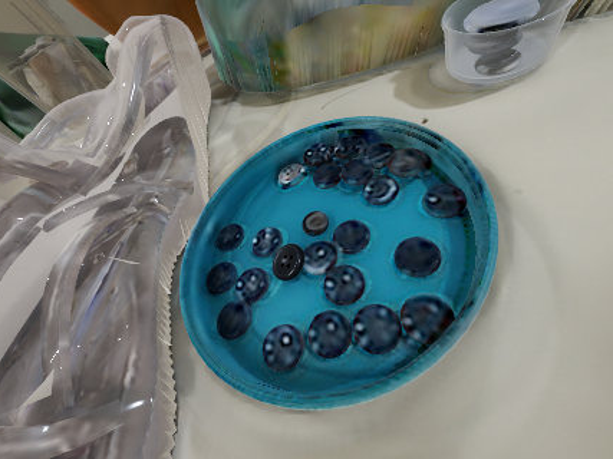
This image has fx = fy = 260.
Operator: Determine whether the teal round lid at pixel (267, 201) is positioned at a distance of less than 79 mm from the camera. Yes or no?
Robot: No.
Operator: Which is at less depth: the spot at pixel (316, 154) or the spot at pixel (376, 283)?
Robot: spot at pixel (376, 283)
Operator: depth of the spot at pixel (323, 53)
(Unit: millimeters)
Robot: 144
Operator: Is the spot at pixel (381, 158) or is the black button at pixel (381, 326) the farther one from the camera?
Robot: spot at pixel (381, 158)
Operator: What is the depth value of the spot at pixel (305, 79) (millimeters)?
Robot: 161
